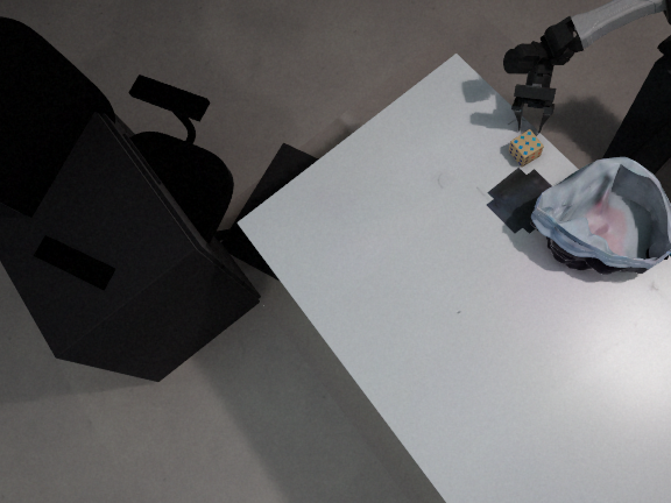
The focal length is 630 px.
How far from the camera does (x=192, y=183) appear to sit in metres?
2.08

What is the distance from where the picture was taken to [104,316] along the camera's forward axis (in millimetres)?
1767

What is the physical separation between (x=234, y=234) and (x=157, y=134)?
494 millimetres

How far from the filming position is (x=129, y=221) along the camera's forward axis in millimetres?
1843

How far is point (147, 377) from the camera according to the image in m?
2.29

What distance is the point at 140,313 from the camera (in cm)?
186.8

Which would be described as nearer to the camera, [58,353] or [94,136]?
[58,353]

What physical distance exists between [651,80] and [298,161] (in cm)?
130.3

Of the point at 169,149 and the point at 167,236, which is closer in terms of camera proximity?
the point at 167,236

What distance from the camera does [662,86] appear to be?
1.80 metres

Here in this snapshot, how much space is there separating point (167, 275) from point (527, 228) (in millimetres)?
988

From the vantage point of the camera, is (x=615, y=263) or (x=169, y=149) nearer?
(x=615, y=263)

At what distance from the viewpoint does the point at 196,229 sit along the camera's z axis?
200.5cm

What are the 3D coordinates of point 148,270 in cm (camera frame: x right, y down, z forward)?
(-53.4, 5.5, 178.6)

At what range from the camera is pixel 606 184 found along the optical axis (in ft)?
4.96

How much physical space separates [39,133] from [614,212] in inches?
62.79

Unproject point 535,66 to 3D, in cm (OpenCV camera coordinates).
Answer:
(47.8, -44.2, 152.8)

